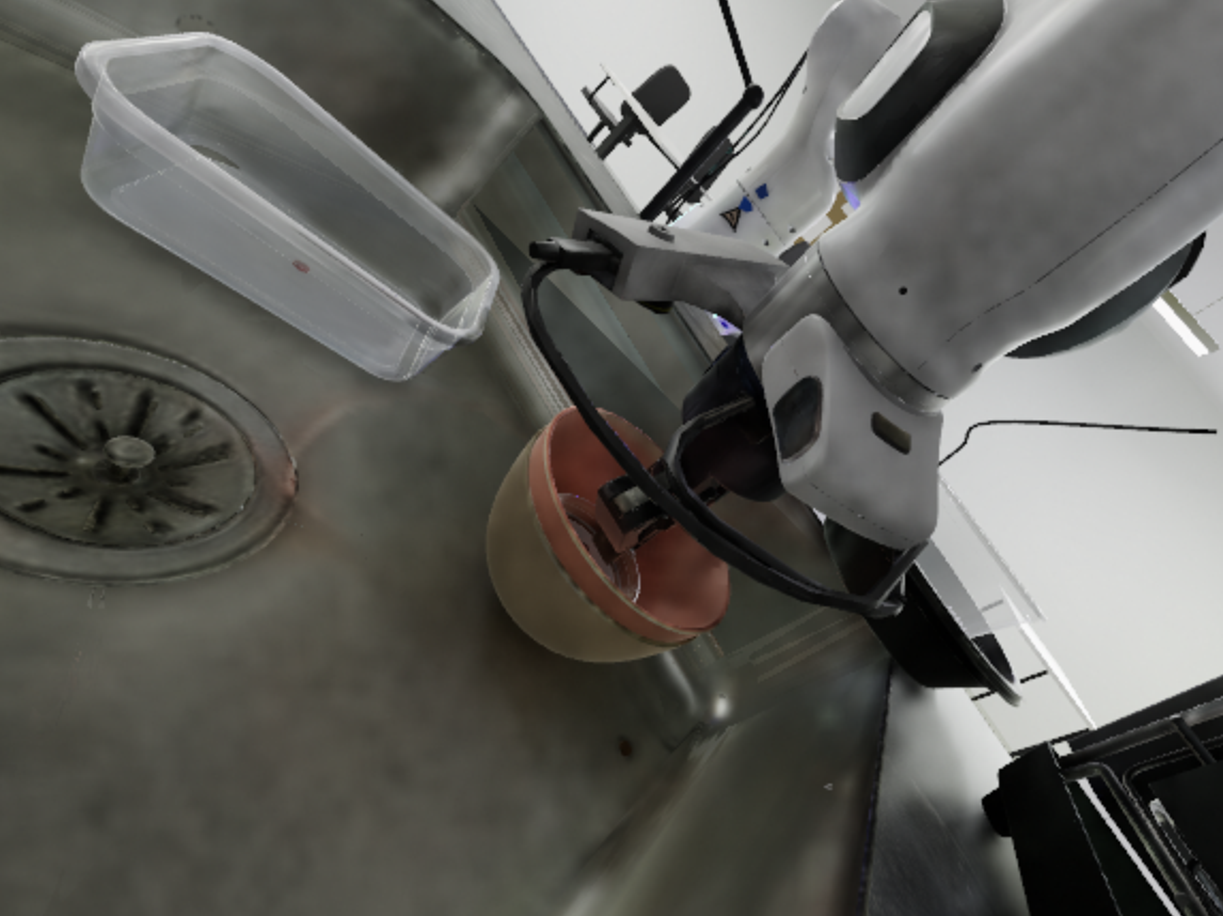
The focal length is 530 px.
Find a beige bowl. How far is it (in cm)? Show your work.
Position in the image: (509, 554)
Edge pixels: (501, 483), (629, 659)
Size in pixels = sqrt((629 - 501)^2 + (659 - 483)^2) = 218 px
Actual size ≈ 11.3 cm
Distance from the camera = focal length * actual size / size in pixels = 530 * 11.3 / 218 = 27.5 cm
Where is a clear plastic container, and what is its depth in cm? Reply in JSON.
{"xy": [368, 238], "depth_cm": 37.5}
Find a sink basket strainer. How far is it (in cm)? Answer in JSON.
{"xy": [152, 470], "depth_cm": 22.2}
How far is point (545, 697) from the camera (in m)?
0.287
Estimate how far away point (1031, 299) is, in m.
0.167
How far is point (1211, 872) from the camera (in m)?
0.181
